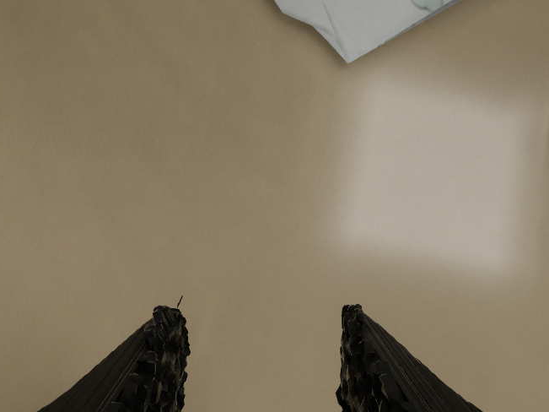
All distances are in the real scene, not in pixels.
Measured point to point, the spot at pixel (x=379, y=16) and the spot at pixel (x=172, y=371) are 16.3 cm apart.
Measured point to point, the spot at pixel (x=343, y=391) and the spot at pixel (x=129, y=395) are 4.5 cm apart.
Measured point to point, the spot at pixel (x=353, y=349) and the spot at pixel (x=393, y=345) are 1.0 cm apart.
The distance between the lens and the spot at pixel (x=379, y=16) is 19.9 cm.
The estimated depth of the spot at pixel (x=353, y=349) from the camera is 8.6 cm.
